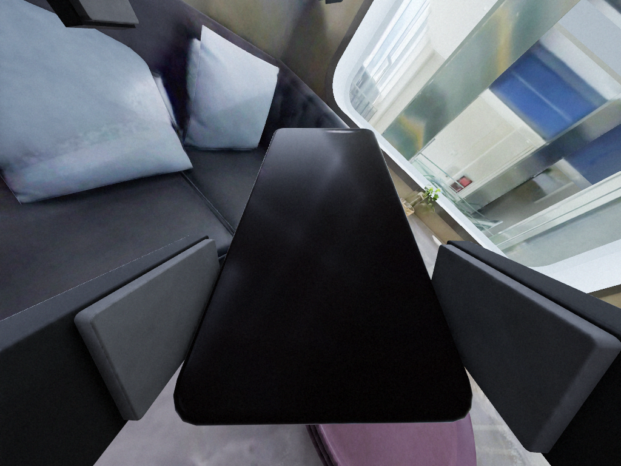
how much farther the glass vase at pixel (419,192) is than the spot at (90,61): 549 mm
the spot at (409,266) depth (from camera): 66 mm
range to the black phone at pixel (315,236): 74 mm
depth of the pale blue cushion at pixel (224,108): 723 mm
sensor-to-spot at (370,432) distance: 206 mm
depth to the spot at (229,277): 63 mm
